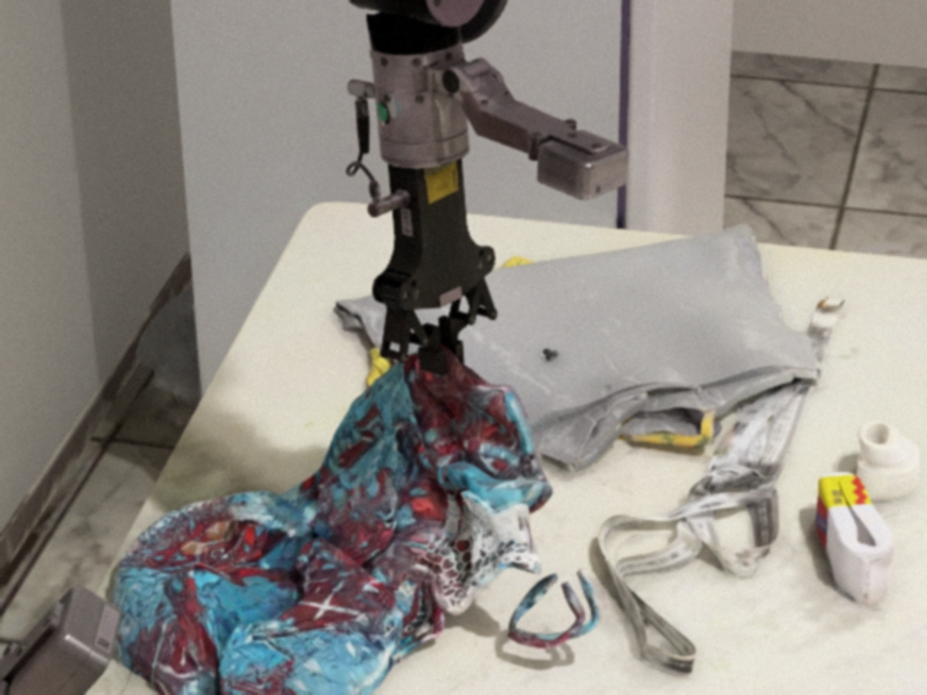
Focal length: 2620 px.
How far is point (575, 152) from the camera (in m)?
1.553
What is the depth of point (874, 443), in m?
1.843
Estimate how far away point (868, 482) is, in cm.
185.2
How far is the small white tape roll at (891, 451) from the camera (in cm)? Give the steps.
True span: about 5.3 cm
Edge pixels: (889, 424), (889, 499)
Span in pixels = 499 - 424 = 75 px
Depth = focal length * true span / span in pixels = 2620 * 5.3 / 75 = 185.1 cm
